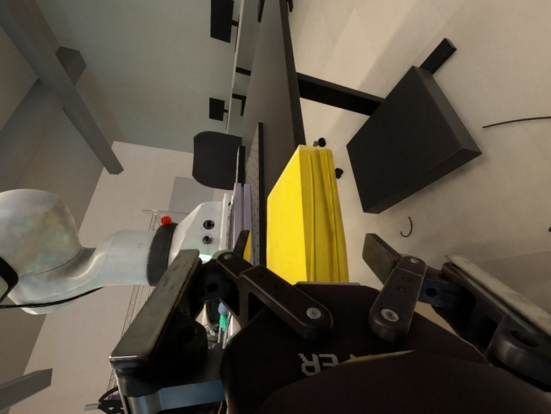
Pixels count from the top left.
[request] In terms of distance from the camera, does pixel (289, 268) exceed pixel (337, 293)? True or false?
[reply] true
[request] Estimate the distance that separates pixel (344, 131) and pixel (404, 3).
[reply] 66.7 cm
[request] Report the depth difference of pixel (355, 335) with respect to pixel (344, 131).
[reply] -138.0 cm
